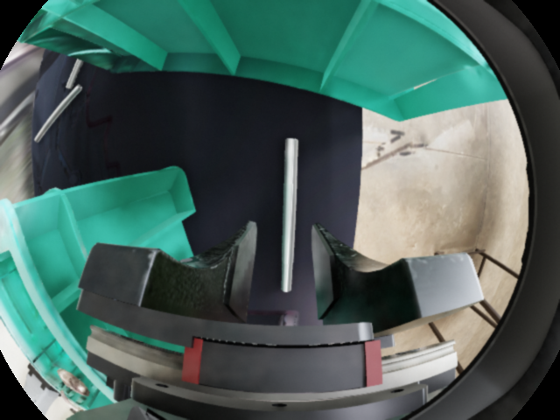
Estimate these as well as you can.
<question>Tell me the sideways offset of point (437, 57) relative to the end effector. No need to be exact.</question>
<answer>right: 8 centimeters</answer>
<question>how far in front of the tool tip is point (430, 31), along the approach
No need to be exact.</question>
<answer>1 centimeter</answer>
<question>State the lateral offset of point (438, 49) with respect to the gripper tips. No need to be exact.</question>
<answer>right: 7 centimeters</answer>
<question>How far is it, along the gripper's heading, from the fingertips to point (437, 57)? No need to be exact.</question>
<answer>2 centimeters</answer>
<question>Is point (430, 31) sitting left or right of the fingertips?</question>
<answer>right</answer>
